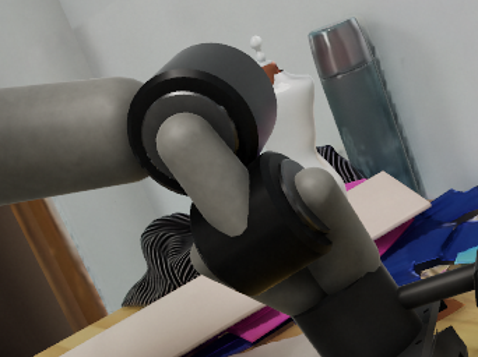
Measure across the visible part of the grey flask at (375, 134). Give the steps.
True span ≈ 6.5 cm
Edge pixels: (343, 145), (396, 127)
Apparent span = √((396 − 343)² + (145 − 127)²) = 56 px
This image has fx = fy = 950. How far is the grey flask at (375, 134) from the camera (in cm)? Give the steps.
Distance = focal length × true span ÷ apparent span = 950 × 6.5 ÷ 56 = 110.3 cm
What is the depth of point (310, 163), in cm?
64.3
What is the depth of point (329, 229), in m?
0.462
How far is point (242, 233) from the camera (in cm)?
44.4
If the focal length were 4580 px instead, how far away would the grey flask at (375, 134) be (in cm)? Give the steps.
Distance = focal length × true span ÷ apparent span = 4580 × 6.5 ÷ 56 = 531.6 cm
